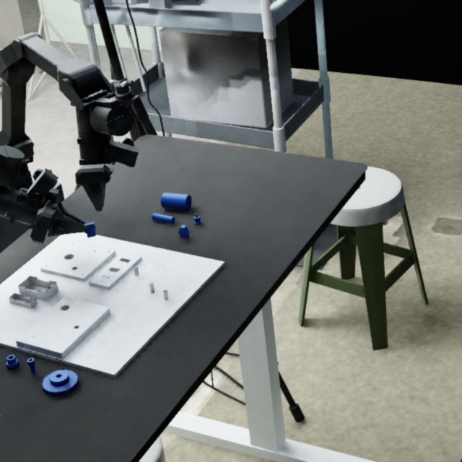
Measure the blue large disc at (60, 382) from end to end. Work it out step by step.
True size ≈ 6.2 cm
Endpoints: (42, 389), (77, 377)
Size in the image = √((77 − 42)² + (389 − 377)²) = 37 px
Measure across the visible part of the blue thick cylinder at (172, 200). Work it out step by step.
True size ≈ 6.5 cm
Endpoints: (160, 200), (191, 202)
Size in the image = √((191 − 160)² + (202 − 200)²) = 31 px
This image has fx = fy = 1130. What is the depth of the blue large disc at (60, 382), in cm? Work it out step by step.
Distance from the camera = focal length × true size / size in the image = 1130 × 6.2 / 37 = 189.4 cm
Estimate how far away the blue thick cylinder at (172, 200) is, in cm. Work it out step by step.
Distance from the camera = focal length × true size / size in the image = 1130 × 6.5 / 31 = 236.9 cm
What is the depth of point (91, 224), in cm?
219.2
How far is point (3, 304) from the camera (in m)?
2.163
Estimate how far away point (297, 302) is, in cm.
361.0
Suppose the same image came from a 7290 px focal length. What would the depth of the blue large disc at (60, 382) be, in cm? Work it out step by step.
Distance from the camera = focal length × true size / size in the image = 7290 × 6.2 / 37 = 1221.6 cm
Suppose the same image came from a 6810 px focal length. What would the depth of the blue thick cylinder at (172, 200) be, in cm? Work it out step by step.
Distance from the camera = focal length × true size / size in the image = 6810 × 6.5 / 31 = 1427.9 cm
